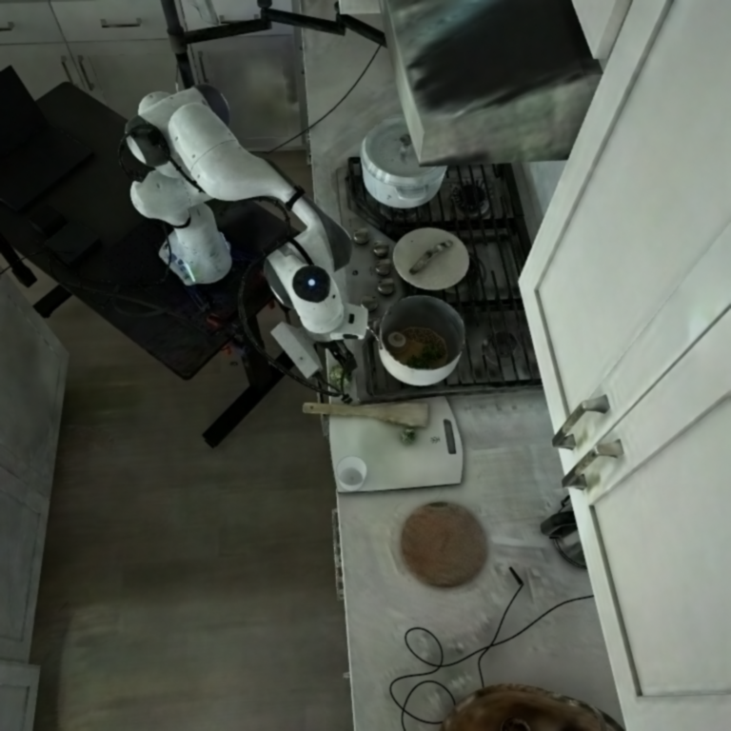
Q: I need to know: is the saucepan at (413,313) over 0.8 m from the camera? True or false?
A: true
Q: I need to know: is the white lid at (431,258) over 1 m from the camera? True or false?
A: true
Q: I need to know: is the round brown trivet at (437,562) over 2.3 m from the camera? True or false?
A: false
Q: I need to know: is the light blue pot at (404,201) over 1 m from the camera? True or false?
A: true
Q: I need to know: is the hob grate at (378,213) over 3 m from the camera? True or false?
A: false
